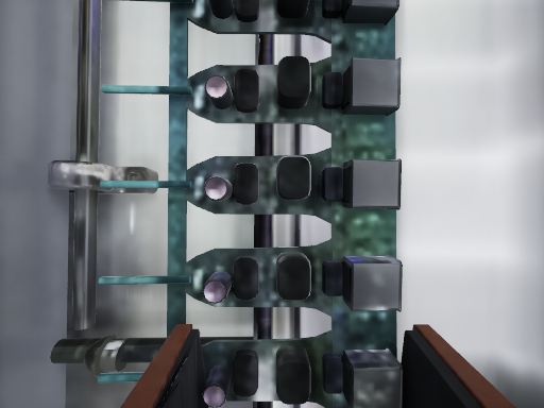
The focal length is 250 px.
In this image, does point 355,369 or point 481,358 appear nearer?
point 355,369

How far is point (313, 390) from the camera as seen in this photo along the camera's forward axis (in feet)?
0.248

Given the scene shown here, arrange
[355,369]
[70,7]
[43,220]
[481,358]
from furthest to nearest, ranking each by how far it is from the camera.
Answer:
[70,7] → [43,220] → [481,358] → [355,369]

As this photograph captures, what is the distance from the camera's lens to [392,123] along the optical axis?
77 millimetres

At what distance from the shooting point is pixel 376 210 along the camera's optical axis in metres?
0.076

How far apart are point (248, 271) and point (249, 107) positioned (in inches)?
1.93

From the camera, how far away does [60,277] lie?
20.6cm

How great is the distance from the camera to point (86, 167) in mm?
190

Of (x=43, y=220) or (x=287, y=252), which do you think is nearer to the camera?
(x=287, y=252)

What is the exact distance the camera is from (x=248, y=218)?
0.235 meters

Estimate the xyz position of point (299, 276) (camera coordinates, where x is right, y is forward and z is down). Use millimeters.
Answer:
(7, 68, 20)

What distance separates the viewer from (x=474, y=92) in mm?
119

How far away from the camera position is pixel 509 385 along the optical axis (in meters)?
0.116

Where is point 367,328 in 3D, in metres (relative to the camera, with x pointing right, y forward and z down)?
(0.029, 0.076, 0.038)

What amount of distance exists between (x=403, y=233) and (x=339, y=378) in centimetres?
7.3

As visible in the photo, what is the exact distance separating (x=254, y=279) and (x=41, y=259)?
20.8cm

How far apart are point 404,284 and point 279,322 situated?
6.2cm
